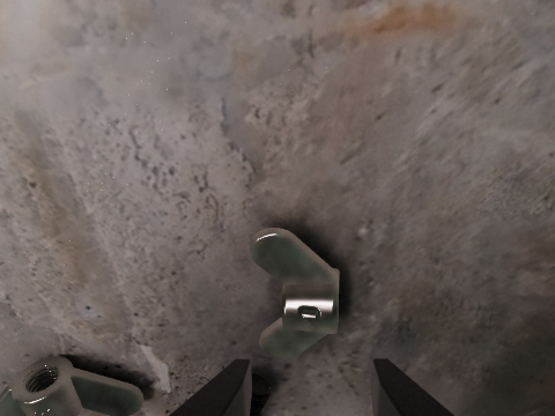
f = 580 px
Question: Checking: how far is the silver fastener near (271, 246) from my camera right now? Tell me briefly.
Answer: About 6.3 in.

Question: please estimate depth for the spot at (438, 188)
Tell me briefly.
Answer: That's 6.5 in.

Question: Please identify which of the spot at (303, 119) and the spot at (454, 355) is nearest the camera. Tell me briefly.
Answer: The spot at (303, 119), it seems.

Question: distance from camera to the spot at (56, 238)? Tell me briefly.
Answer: Maybe 7.0 in.

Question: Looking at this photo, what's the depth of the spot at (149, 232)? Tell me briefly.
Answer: The camera is 6.9 in from the spot at (149, 232).

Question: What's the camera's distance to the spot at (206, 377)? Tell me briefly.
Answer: 8.1 in or so.

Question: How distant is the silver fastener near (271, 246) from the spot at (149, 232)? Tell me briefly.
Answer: roughly 1.6 in

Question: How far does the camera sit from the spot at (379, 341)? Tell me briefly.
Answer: Looks like 7.6 in.

